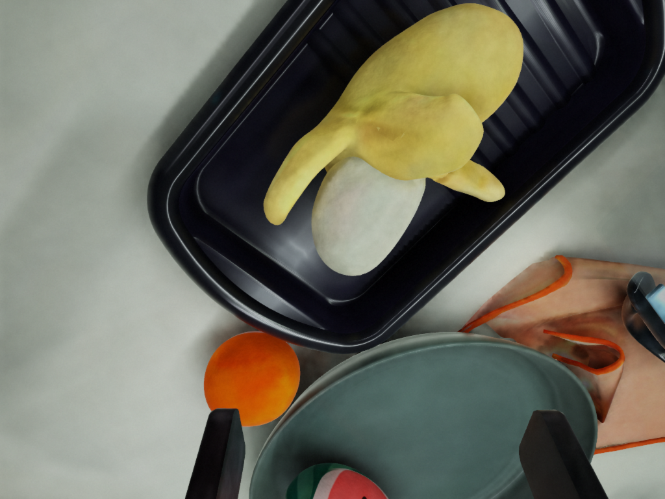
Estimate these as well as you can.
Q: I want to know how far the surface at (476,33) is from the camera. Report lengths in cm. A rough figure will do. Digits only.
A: 16
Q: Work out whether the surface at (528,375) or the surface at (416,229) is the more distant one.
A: surface at (528,375)
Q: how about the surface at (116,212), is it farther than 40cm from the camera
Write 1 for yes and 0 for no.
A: 0
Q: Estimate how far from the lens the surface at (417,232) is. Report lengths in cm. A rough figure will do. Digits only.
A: 25
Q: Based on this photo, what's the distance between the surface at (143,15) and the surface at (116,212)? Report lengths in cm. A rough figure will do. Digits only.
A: 10
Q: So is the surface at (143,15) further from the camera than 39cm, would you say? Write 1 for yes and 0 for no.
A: 0
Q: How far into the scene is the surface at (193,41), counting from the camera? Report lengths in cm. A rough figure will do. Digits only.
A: 19
